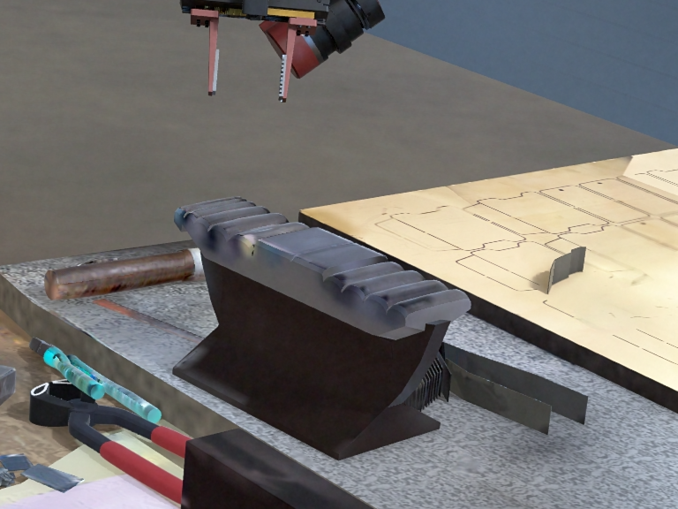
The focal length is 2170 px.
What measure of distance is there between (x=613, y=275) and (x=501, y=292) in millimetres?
128

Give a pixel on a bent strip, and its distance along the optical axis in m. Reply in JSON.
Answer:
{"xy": [513, 401], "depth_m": 1.661}

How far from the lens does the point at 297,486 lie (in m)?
1.385

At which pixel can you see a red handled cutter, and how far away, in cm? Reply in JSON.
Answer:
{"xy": [69, 401], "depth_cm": 164.9}

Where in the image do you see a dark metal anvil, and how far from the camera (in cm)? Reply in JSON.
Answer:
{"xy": [293, 294], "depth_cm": 160.6}

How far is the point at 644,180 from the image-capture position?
2.254 meters

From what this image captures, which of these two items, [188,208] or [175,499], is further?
[188,208]

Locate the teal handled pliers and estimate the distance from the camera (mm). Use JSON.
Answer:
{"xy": [71, 371], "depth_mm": 1661}

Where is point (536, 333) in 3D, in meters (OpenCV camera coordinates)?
(0.166, 0.066, 1.820)

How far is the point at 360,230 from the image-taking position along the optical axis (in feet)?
6.594

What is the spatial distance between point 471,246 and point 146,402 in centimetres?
43.7

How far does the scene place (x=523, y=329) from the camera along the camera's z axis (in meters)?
1.831

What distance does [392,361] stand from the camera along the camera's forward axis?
1.572 meters

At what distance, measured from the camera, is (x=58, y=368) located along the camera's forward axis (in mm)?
1695

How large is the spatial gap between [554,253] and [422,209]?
15.2 cm

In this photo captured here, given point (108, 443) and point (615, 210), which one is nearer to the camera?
point (108, 443)

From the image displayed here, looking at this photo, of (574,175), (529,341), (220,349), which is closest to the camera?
(220,349)

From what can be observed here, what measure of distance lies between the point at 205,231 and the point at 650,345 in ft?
1.293

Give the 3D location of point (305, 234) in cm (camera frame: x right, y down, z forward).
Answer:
(-2.6, -1.5, 164.9)

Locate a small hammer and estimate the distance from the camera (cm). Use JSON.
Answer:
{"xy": [107, 274], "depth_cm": 182.2}

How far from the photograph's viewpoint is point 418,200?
211.5 cm

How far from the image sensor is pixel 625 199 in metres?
2.185
